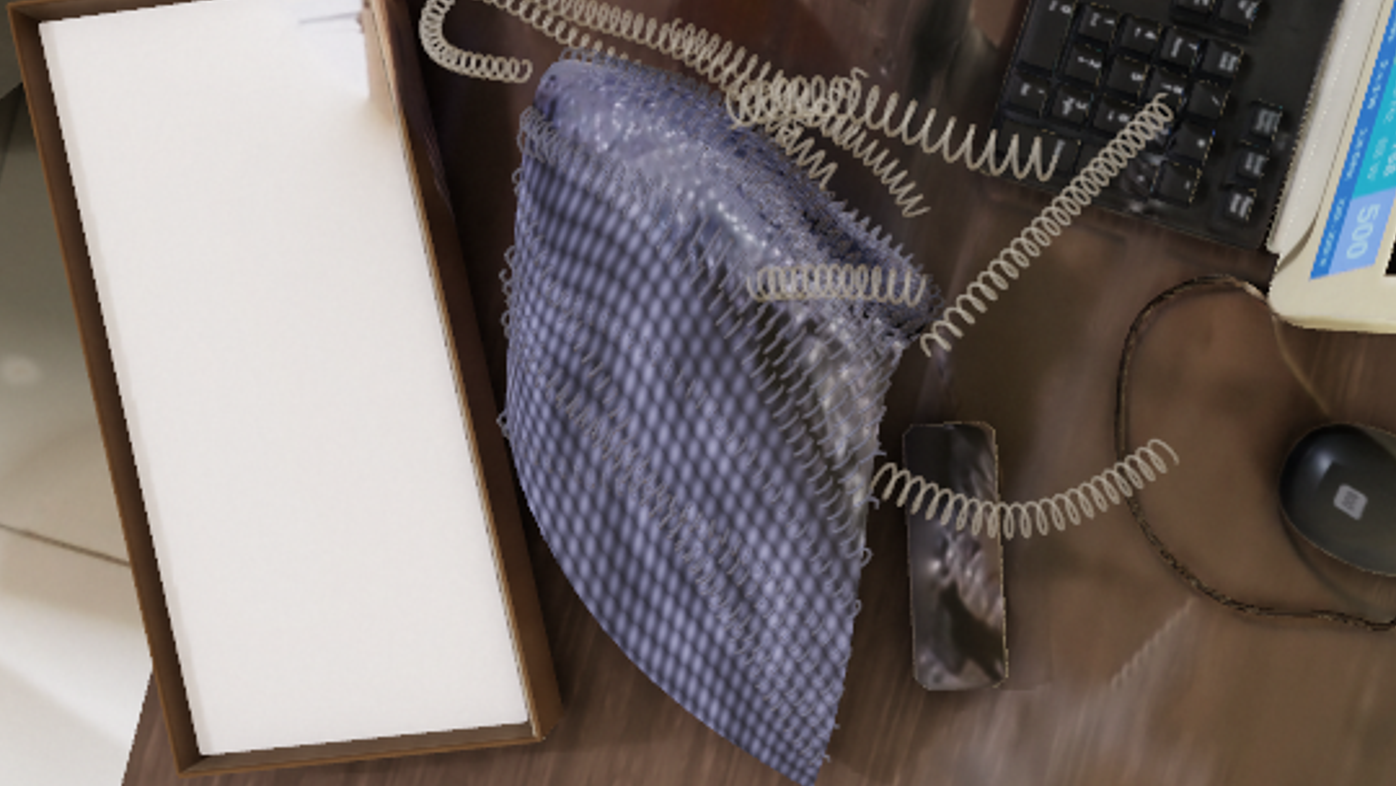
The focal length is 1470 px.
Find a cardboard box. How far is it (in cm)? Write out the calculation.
Position in the image: (497, 510)
Opposite edges: (96, 411), (477, 326)
Apparent size = √((477 − 96)² + (411 − 326)²) = 390 px
Actual size ≈ 16.8 cm
Distance from the camera = focal length × actual size ÷ apparent size = 1470 × 16.8 ÷ 390 = 63.3 cm
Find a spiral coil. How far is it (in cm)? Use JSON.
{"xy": [433, 53], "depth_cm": 59.4}
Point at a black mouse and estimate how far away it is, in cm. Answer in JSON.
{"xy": [1324, 492], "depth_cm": 62.5}
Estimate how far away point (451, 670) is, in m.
0.634
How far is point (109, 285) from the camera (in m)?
0.641
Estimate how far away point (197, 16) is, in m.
0.636
